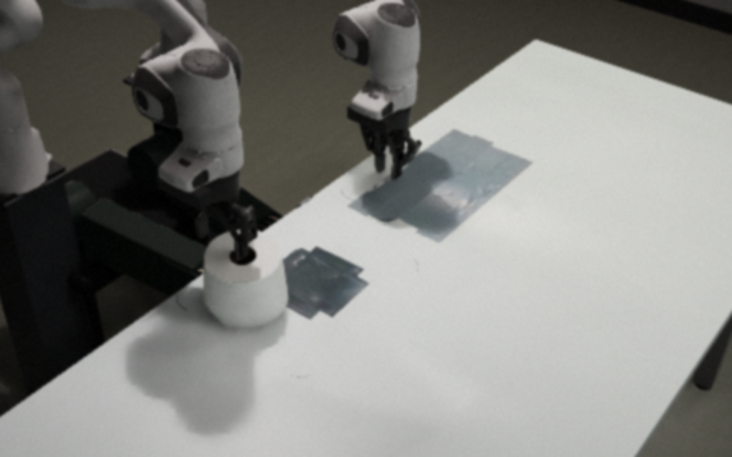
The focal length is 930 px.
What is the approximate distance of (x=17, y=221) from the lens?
1909 mm

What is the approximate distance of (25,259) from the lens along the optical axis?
1966 mm

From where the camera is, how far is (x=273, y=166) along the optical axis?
125.10 inches

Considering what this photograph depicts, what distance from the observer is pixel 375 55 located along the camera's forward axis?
1649 mm

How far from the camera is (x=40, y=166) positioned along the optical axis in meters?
1.920

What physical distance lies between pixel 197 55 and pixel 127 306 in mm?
1444

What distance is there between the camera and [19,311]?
2.102 m

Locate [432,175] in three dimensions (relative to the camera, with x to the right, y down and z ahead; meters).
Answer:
(0.135, -0.105, 1.858)

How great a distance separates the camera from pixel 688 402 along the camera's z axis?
93.57 inches

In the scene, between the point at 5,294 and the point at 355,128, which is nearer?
the point at 5,294

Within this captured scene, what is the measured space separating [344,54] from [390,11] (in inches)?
4.98

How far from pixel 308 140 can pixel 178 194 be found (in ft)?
6.405

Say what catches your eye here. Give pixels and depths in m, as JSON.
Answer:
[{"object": "white toilet paper roll", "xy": [265, 297], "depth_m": 1.477}]

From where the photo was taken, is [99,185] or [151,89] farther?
[99,185]

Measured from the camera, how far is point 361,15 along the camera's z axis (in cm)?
166.0

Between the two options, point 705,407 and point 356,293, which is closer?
point 356,293

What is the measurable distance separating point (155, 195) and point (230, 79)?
3.529ft

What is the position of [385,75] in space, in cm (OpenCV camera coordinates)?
(3.6, -27.5, 166.1)
